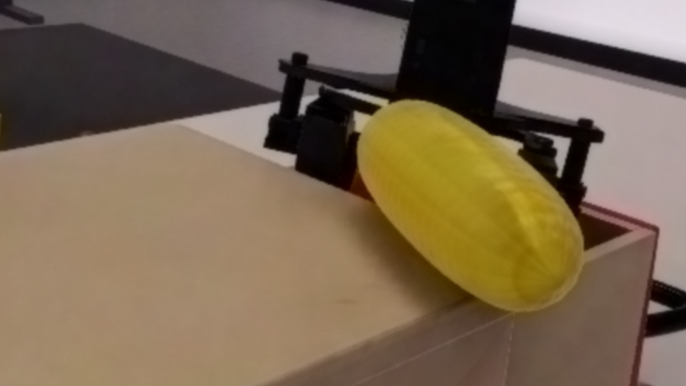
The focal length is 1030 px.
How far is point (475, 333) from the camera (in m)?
0.241
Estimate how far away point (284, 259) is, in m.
0.245
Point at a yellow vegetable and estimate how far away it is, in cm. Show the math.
Position in the image: (483, 185)
Opposite edges: (424, 257), (513, 153)
Size in the image = sqrt((513 - 424)**2 + (257 - 153)**2) = 137 px
True size ~ 3.1 cm
Distance = focal length * true size / size in the image = 1030 * 3.1 / 137 = 23.3 cm
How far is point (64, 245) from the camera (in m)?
0.244
